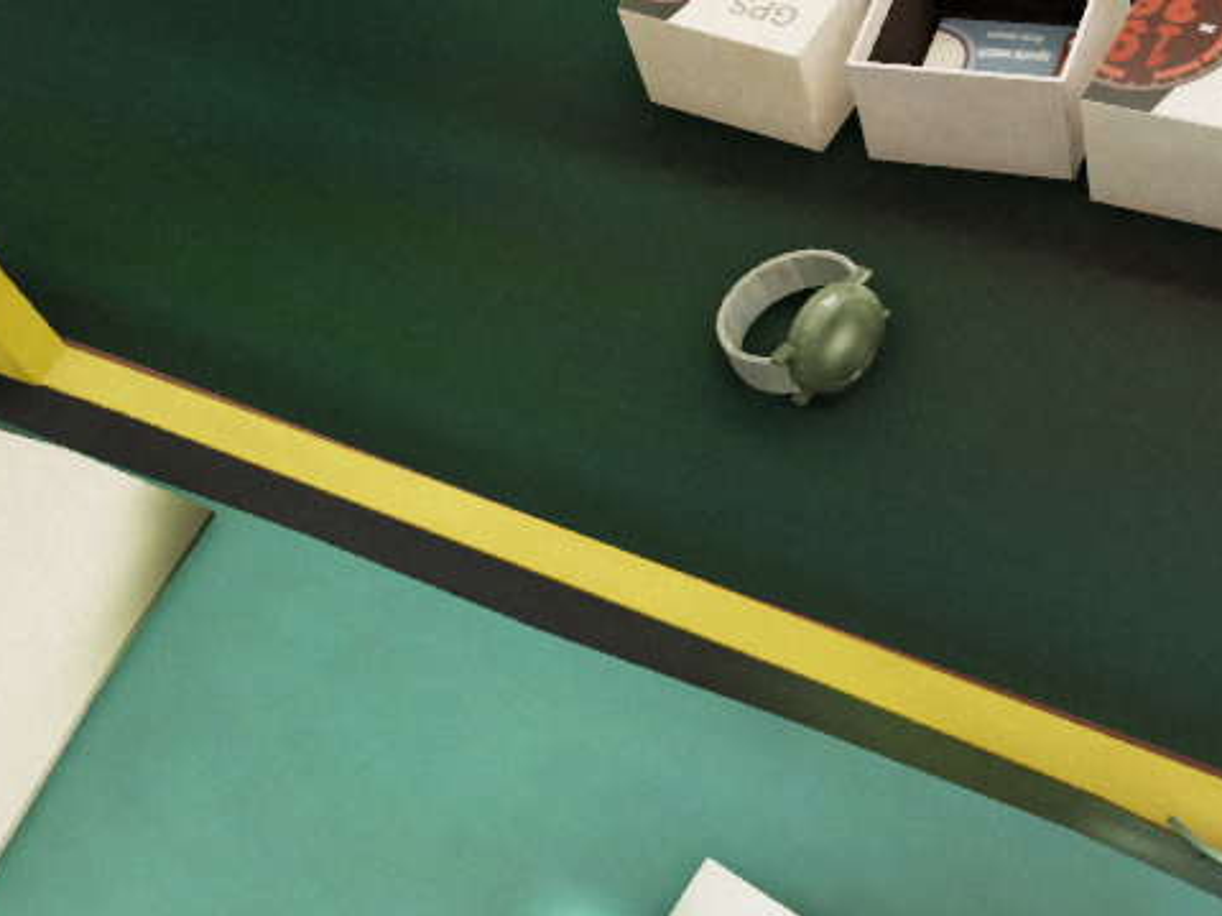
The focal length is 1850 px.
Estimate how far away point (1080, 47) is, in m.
0.77
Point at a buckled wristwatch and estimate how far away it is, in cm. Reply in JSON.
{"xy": [815, 358], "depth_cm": 76.9}
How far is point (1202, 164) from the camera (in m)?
0.74
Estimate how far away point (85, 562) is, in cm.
87.3
